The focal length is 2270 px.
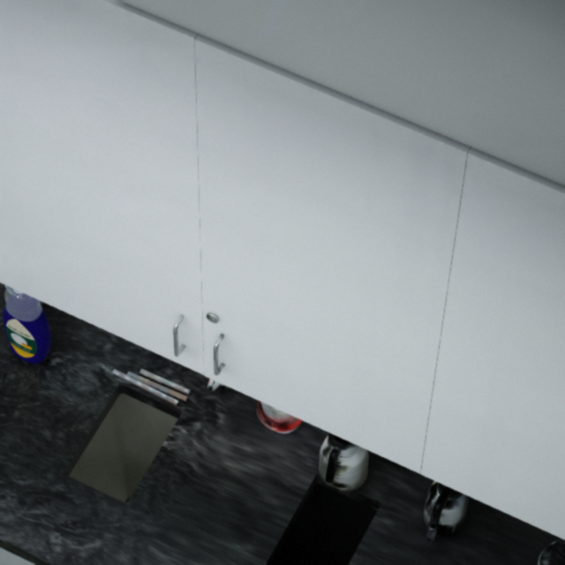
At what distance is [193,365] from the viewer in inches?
160.71

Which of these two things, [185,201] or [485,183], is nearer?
[485,183]

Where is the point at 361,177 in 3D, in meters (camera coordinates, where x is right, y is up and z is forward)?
(0.116, 0.155, 3.334)

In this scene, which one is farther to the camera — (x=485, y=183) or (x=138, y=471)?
(x=138, y=471)

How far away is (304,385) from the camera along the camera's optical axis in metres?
3.937

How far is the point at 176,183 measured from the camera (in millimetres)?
3603

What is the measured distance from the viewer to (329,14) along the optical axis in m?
3.076

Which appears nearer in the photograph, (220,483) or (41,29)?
(41,29)

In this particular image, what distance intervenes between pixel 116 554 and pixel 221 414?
0.369 metres

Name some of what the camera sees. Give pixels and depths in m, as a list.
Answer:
- wall cupboard door (374, 202): 3.372 m
- blue dish soap bottle (25, 342): 4.555 m
- slim rod (140, 380): 4.602 m

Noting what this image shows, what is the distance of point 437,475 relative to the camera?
396.6 centimetres

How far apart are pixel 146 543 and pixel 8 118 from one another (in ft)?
3.527

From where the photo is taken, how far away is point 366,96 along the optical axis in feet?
10.455

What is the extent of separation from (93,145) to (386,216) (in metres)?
0.533

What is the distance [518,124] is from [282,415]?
1504 mm

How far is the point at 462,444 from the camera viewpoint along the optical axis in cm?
383.4

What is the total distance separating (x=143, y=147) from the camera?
3.565m

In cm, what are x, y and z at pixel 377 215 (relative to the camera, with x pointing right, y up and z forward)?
(14.2, 10.0, 339.7)
